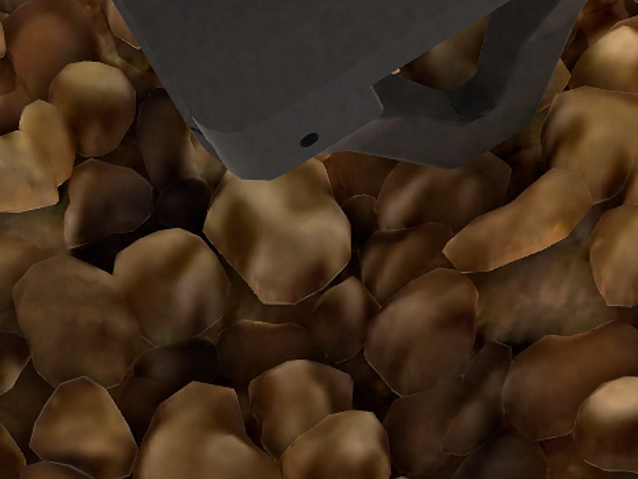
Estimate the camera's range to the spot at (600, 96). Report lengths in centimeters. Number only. 52.3
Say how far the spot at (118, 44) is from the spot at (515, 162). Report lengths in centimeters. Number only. 6.4
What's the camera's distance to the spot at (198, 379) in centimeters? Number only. 54.0
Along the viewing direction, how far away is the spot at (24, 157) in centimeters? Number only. 54.2
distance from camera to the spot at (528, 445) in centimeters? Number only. 51.6
